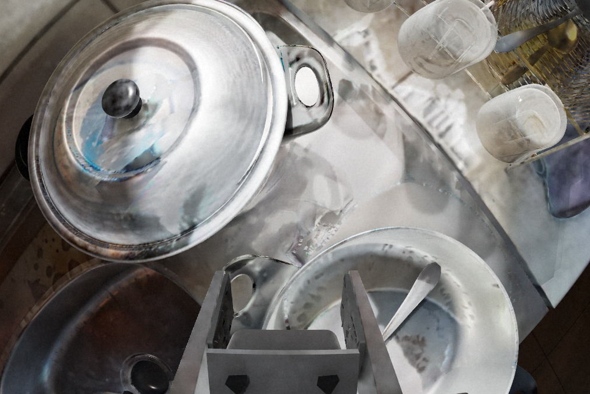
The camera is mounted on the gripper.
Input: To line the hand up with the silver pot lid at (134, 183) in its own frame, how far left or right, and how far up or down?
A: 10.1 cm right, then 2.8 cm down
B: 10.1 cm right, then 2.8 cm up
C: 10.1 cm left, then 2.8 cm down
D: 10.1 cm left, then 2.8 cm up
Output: D
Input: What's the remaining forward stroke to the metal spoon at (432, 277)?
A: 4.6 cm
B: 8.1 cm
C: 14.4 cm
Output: C
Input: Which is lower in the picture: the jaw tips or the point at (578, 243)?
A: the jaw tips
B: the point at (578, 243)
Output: A
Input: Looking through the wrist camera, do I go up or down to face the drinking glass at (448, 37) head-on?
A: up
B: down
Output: A
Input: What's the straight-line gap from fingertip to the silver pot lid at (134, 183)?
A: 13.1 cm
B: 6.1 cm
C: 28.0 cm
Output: A
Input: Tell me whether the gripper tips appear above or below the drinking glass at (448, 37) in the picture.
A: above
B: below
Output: B
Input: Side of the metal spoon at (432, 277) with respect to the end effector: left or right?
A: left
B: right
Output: B
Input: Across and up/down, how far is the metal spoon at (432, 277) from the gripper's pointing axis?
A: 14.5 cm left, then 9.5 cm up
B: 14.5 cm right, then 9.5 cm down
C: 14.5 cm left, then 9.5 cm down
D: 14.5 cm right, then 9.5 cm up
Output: B
